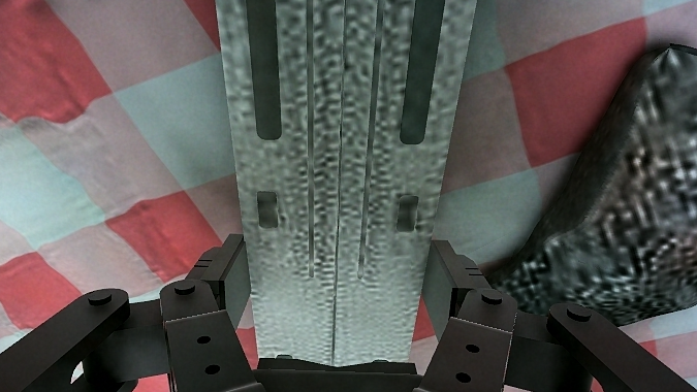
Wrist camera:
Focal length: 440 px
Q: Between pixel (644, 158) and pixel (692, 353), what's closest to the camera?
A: Pixel (644, 158)
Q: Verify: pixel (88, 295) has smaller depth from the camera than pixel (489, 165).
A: Yep
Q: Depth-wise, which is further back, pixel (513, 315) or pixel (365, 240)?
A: Pixel (365, 240)
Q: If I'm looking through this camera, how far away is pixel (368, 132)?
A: Approximately 12.0 cm
